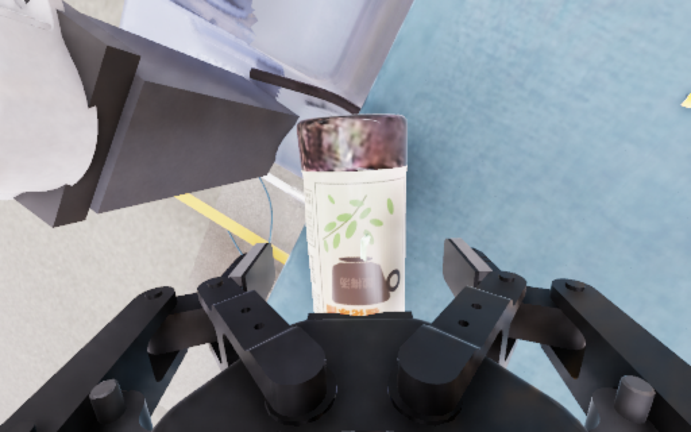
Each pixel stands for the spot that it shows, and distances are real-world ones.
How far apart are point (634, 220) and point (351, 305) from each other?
0.189m

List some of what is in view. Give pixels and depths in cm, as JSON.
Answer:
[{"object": "brown bottle", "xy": [355, 169], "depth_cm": 15.4}]

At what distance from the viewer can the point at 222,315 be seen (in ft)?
0.256

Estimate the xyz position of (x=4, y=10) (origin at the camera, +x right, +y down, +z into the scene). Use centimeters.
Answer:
(-21.8, -13.2, 18.8)

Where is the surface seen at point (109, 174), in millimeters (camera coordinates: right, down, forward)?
(-216, -38, 270)

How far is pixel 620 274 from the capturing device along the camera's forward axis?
197 millimetres

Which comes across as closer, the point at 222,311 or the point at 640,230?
the point at 222,311

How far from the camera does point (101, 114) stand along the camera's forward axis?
23.7 cm

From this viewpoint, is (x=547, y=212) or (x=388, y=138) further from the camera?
(x=547, y=212)

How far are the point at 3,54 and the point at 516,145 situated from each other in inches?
13.07

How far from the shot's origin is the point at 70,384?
64 millimetres

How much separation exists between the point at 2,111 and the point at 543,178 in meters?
0.350

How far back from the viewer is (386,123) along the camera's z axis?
0.502 feet

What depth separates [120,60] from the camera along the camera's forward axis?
0.224 meters

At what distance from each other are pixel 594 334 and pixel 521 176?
0.472 ft

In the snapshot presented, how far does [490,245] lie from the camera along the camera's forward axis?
0.211 meters

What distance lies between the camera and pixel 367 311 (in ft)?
0.577

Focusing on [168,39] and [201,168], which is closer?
[201,168]
